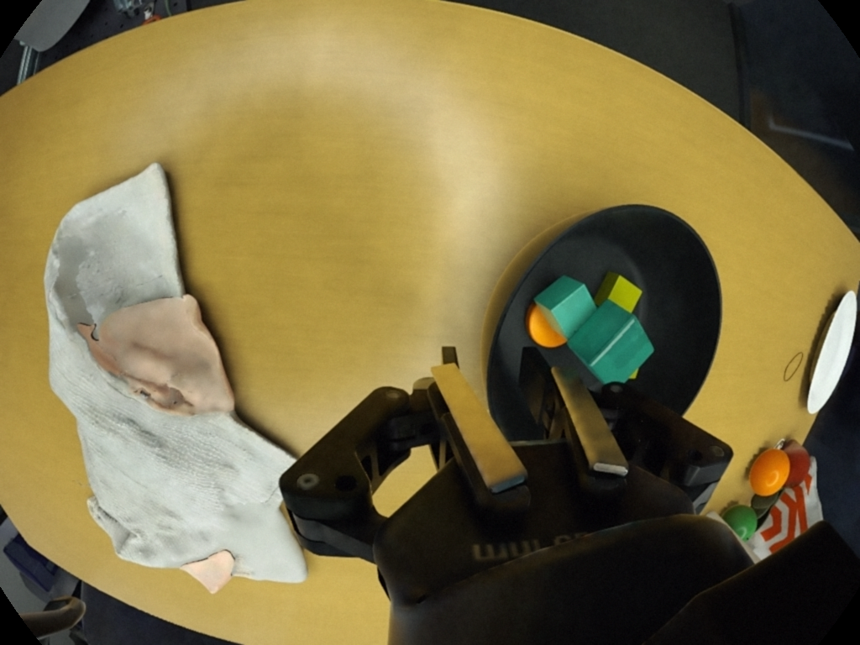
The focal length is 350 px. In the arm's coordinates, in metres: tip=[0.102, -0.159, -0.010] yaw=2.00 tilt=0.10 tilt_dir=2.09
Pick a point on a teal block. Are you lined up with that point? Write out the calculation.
Teal block: at (566, 295)
Going straight down, the gripper lands at: (481, 353)
Gap right in the image ≈ 0.053 m
Gap up in the image ≈ 0.030 m
Image right, in the arm's axes = (cos(yaw), sin(yaw)) = (cos(2.00), sin(2.00)) = (-0.416, 0.909)
Image up, in the arm's axes = (-sin(yaw), cos(yaw)) = (-0.909, -0.416)
Move = gap right × image right + gap up × image up = 0.053 × (-0.416, 0.909) + 0.030 × (-0.909, -0.416) = (-0.049, 0.036) m
Target = tip + move = (0.102, -0.159) + (-0.049, 0.036) = (0.053, -0.123) m
Distance to move = √((-0.049)² + 0.036²) = 0.061 m
Lined up (within 0.02 m)? 0.061 ≥ 0.02, so no
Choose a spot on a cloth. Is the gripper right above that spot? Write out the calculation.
Cloth: at (148, 341)
Going straight down, the gripper lands at: (481, 353)
Gap right in the image ≈ -0.216 m
Gap up in the image ≈ 0.004 m
Image right, in the arm's axes = (cos(yaw), sin(yaw)) = (cos(2.00), sin(2.00)) = (-0.416, 0.909)
Image up, in the arm's axes = (-sin(yaw), cos(yaw)) = (-0.909, -0.416)
Move = gap right × image right + gap up × image up = -0.216 × (-0.416, 0.909) + 0.004 × (-0.909, -0.416) = (0.086, -0.198) m
Target = tip + move = (0.102, -0.159) + (0.086, -0.198) = (0.188, -0.357) m
Distance to move = √(0.086² + (-0.198)²) = 0.216 m
Lined up (within 0.02 m)? 0.216 ≥ 0.02, so no
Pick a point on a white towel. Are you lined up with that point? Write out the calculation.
White towel: at (98, 266)
Going straight down, the gripper lands at: (481, 353)
Gap right in the image ≈ -0.266 m
Gap up in the image ≈ 0.059 m
Image right, in the arm's axes = (cos(yaw), sin(yaw)) = (cos(2.00), sin(2.00)) = (-0.416, 0.909)
Image up, in the arm's axes = (-sin(yaw), cos(yaw)) = (-0.909, -0.416)
Move = gap right × image right + gap up × image up = -0.266 × (-0.416, 0.909) + 0.059 × (-0.909, -0.416) = (0.057, -0.266) m
Target = tip + move = (0.102, -0.159) + (0.057, -0.266) = (0.159, -0.425) m
Distance to move = √(0.057² + (-0.266)²) = 0.272 m
Lined up (within 0.02 m)? 0.272 ≥ 0.02, so no
